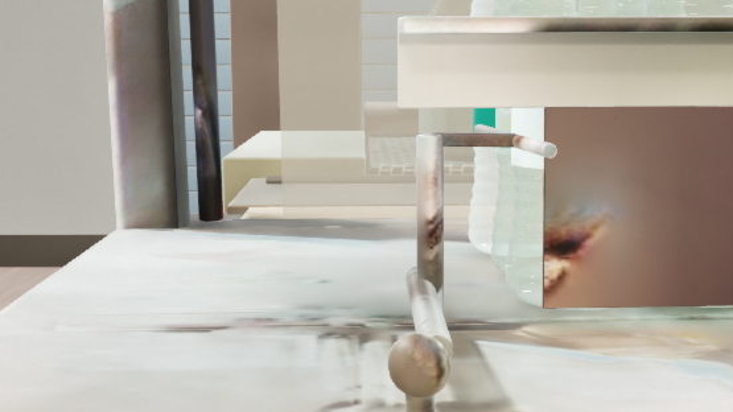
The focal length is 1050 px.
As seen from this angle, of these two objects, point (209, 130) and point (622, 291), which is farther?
point (209, 130)

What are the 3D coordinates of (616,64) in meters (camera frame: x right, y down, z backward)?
(0.114, -0.065, -0.484)

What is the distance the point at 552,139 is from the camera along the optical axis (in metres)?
0.48

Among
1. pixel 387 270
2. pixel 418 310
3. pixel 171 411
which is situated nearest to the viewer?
pixel 171 411

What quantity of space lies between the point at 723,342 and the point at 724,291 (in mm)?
42

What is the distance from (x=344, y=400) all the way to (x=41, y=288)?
0.26 m

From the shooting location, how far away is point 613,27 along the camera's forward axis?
0.46 m

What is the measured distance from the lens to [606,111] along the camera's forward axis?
1.581ft

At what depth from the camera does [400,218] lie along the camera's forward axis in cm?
82.0

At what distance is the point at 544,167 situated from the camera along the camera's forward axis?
483 millimetres

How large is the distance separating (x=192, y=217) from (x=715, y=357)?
0.54 metres

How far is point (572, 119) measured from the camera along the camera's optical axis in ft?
1.58

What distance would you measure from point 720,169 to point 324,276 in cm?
22.8

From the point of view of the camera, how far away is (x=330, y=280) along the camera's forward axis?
59.3cm

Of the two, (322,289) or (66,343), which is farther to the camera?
(322,289)

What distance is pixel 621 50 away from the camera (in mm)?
483

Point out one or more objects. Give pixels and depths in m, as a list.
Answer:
- bent metal rod (418, 375): 0.359 m

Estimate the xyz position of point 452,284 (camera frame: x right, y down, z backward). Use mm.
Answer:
(47, 43, -580)
